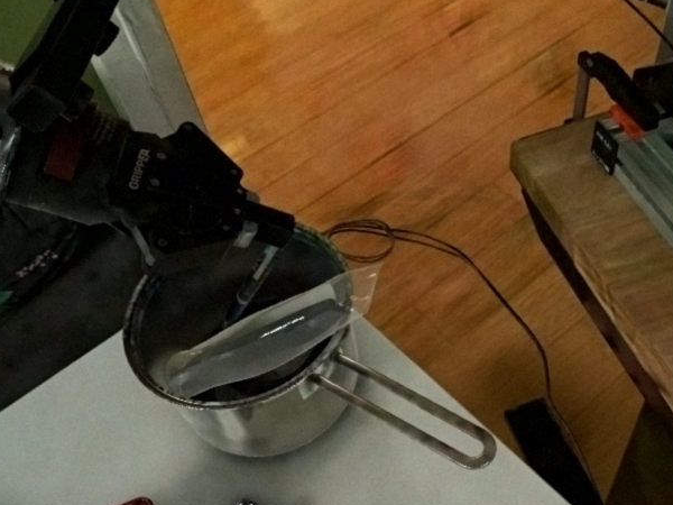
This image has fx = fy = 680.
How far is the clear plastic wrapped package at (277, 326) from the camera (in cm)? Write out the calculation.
Physical size ~ 4.1 cm
Edges: (268, 307), (293, 357)
Size in the image = sqrt((293 - 268)**2 + (357 - 307)**2) = 56 px
Depth = focal length * physical size / size in the image = 680 * 4.1 / 56 = 49.8 cm
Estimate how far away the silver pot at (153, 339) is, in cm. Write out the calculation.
Physical size ~ 12.7 cm
Edges: (244, 455), (352, 327)
Size in the image = sqrt((352 - 244)**2 + (455 - 327)**2) = 167 px
Depth = focal length * physical size / size in the image = 680 * 12.7 / 167 = 51.7 cm
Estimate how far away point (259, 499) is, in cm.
51.1
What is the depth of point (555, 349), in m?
1.362
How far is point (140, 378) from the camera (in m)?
0.468
